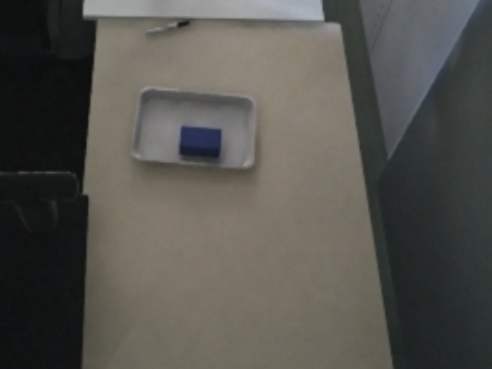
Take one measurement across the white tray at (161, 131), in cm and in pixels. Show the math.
Physical size ≈ 32.9 cm
Edge pixels: (134, 122), (254, 133)
Apparent size = √((254 − 134)² + (133 − 122)²) = 121 px
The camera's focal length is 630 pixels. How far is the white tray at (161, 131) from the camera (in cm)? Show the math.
Distance = focal length × physical size ÷ apparent size = 630 × 32.9 ÷ 121 = 171.3 cm
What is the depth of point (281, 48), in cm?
189.7
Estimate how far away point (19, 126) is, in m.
2.58
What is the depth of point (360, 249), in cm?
159.6
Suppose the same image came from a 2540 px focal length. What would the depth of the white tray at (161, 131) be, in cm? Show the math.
Distance = focal length × physical size ÷ apparent size = 2540 × 32.9 ÷ 121 = 690.6 cm
